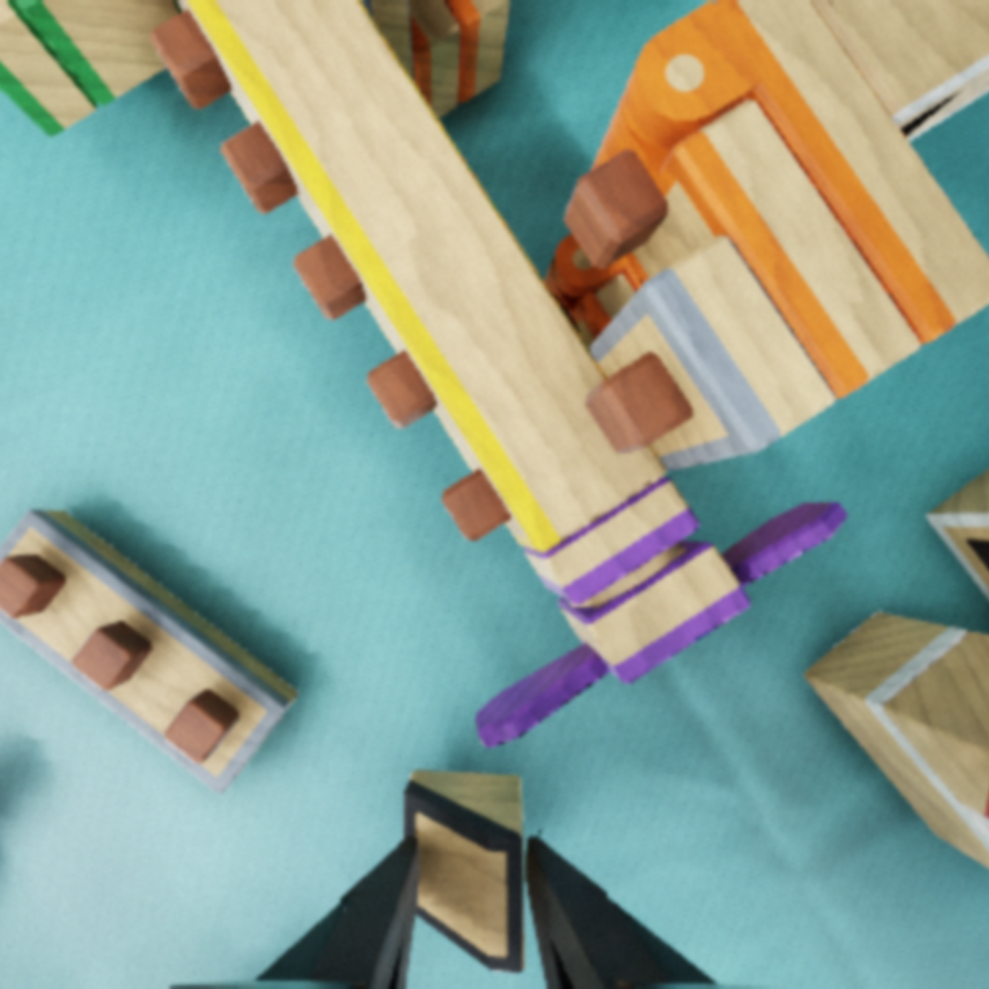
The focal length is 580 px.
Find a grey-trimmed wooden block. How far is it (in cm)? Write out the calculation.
Position in the image: (146, 668)
Endpoints: (2, 542), (260, 745)
Size in pixels = √((260 - 2)² + (745 - 542)²) = 328 px
True size ≈ 9.5 cm
Distance from the camera = focal length × true size / size in pixels = 580 × 9.5 / 328 = 16.8 cm
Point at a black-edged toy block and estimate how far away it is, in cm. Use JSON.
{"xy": [490, 864], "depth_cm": 13.3}
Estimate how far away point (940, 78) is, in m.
0.090
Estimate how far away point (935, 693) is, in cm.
13.9
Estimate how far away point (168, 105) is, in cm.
19.0
